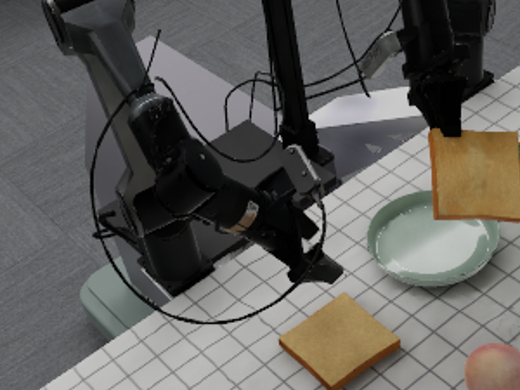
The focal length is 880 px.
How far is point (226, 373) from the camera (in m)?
1.147
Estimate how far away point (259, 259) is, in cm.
128.3
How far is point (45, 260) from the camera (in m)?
2.515
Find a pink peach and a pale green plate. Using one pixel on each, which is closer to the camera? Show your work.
Pink peach: at (489, 364), depth ≈ 99.8 cm
Pale green plate: at (399, 247), depth ≈ 124.4 cm
Comparison: 99.8 < 124.4
Closer to the camera: pink peach
